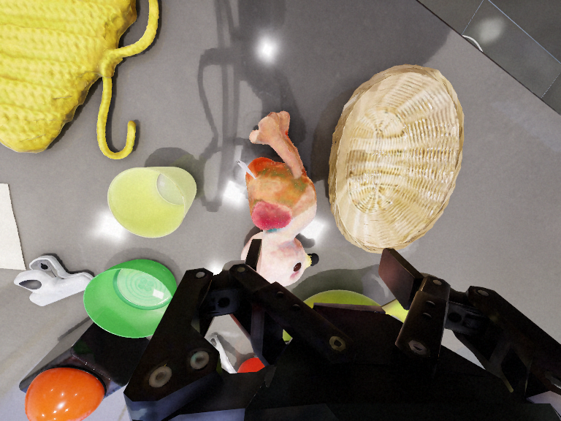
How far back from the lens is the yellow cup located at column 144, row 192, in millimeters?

287

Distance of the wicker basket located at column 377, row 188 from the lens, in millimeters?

331

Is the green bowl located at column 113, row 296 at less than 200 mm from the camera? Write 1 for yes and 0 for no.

0

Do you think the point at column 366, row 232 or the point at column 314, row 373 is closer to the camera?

point at column 314, row 373

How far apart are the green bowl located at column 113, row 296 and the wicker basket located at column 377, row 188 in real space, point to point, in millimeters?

439

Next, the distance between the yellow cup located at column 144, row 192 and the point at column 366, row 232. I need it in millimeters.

304

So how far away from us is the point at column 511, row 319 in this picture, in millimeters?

92

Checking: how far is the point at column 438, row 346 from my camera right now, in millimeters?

71

